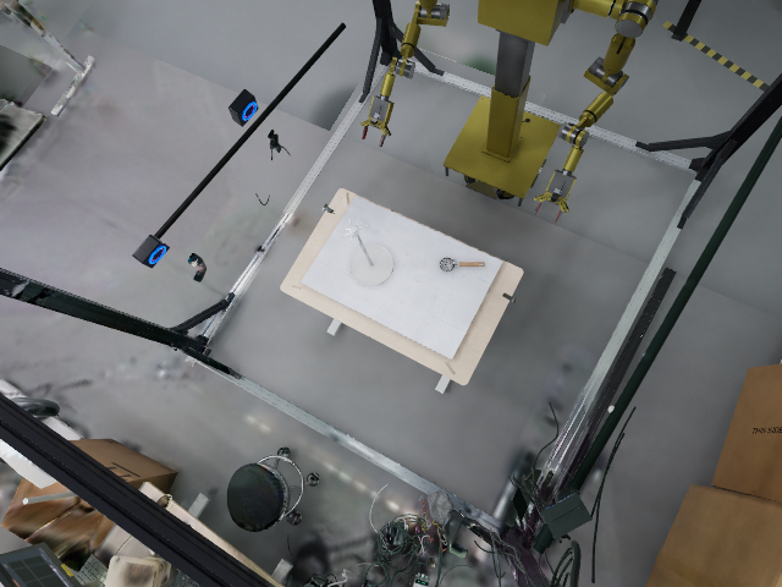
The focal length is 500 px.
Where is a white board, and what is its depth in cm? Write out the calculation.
Location: (440, 297)
Edges: (330, 236), (477, 311)
Apparent span = sqrt((477 - 330)^2 + (311 - 236)^2) = 165 px
Actual span: about 79.1 cm
Distance = focal length * actual span / apparent span = 500 * 79.1 / 165 = 239.7 cm
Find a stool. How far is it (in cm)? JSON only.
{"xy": [262, 511], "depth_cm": 229.8}
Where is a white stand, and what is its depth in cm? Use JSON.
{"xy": [372, 273], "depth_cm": 233.3}
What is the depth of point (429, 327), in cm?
223.9
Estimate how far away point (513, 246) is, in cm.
294.0
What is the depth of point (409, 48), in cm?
214.0
